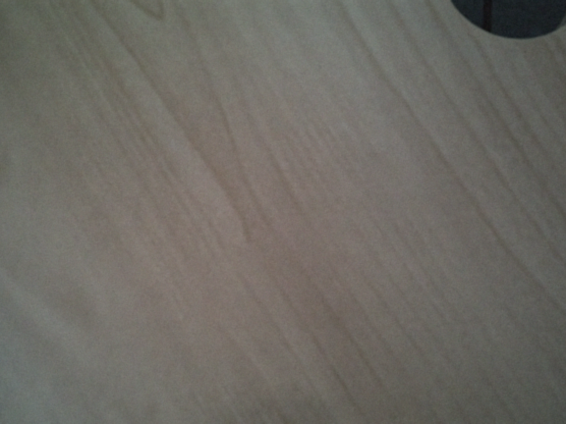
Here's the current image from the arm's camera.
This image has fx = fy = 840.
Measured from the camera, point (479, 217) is 0.250 meters away.
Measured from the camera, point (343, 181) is 0.248 meters away.
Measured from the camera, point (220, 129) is 0.246 meters away.
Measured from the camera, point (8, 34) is 0.244 meters away.
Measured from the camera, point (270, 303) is 0.243 meters away.
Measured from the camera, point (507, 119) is 0.253 meters away.
